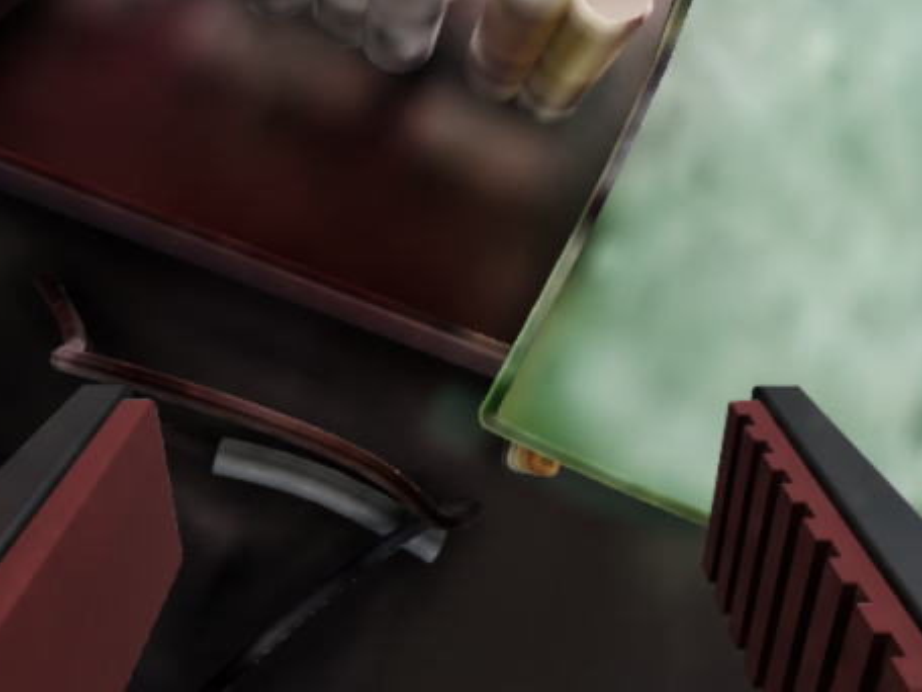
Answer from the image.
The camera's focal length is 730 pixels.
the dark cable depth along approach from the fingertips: 38 millimeters
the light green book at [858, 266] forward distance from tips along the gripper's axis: 81 millimeters
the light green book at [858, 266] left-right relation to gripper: Right
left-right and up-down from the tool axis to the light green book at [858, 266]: Right: 89 millimeters / down: 10 millimeters
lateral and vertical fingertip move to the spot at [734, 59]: Right: 64 millimeters / up: 30 millimeters
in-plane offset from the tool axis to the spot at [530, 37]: Right: 15 millimeters / up: 38 millimeters
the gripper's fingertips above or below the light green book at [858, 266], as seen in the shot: Below
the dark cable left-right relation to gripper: Left
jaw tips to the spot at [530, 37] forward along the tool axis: 75 millimeters
